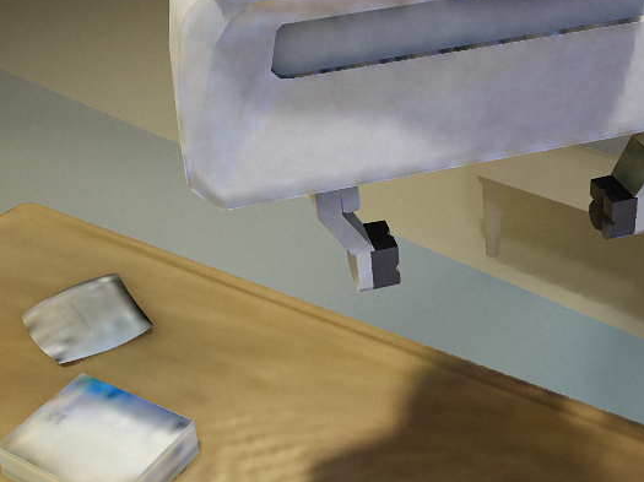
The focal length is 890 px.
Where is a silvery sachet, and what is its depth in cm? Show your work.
Location: (106, 326)
Edges: (38, 344), (132, 297)
Apparent size = √((132 - 38)² + (344 - 297)²) = 105 px
Actual size ≈ 7.6 cm
Depth = focal length · actual size / apparent size = 890 · 7.6 / 105 = 64.4 cm
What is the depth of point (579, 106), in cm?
27.4
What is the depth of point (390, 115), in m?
0.259
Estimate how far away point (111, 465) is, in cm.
52.5
